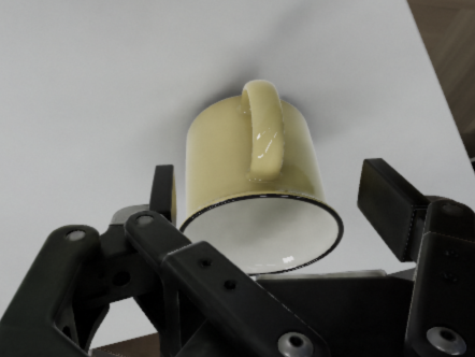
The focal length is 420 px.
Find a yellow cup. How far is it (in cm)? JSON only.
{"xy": [271, 219], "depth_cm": 29.5}
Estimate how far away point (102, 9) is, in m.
0.227
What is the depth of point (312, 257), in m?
0.263
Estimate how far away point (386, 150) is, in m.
0.314
